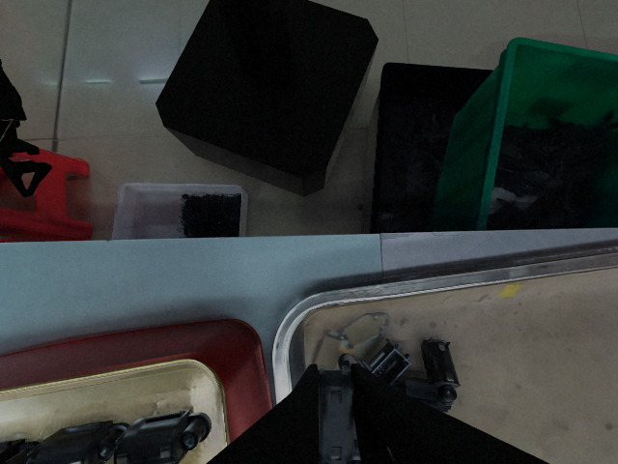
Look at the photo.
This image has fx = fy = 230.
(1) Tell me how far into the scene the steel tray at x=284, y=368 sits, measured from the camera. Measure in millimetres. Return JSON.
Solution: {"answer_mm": 149}
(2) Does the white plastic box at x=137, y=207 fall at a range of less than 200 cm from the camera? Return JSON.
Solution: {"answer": true}
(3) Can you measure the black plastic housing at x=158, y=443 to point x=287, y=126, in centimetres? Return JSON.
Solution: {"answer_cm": 76.6}
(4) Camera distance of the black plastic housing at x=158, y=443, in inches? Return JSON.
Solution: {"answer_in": 3.8}
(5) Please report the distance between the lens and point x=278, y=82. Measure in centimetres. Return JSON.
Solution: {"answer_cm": 73.5}
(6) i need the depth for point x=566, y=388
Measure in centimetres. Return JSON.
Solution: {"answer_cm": 16.1}
